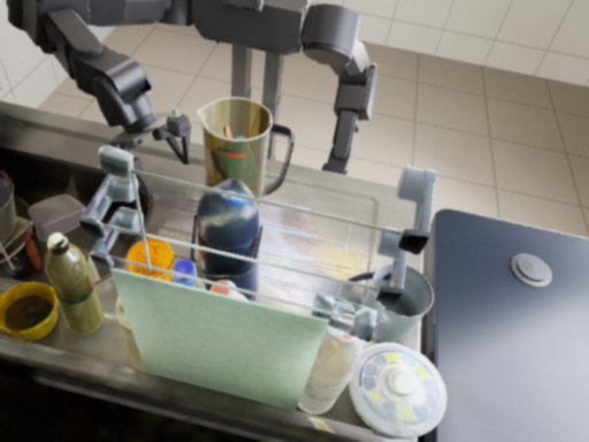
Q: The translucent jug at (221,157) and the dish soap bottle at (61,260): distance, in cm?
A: The straight-line distance between the translucent jug at (221,157) and the dish soap bottle at (61,260) is 35.8 centimetres.
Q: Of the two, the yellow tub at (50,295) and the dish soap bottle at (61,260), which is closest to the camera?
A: Of the dish soap bottle at (61,260) and the yellow tub at (50,295), the one nearer the lens is the dish soap bottle.
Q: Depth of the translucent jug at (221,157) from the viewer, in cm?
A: The scene depth at the translucent jug at (221,157) is 97.5 centimetres.
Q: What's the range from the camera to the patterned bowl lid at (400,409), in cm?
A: In camera coordinates, the patterned bowl lid at (400,409) has a depth of 78.6 centimetres.
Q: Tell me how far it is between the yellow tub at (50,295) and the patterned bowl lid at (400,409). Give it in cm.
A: The direct distance between the yellow tub at (50,295) and the patterned bowl lid at (400,409) works out to 63.2 centimetres.
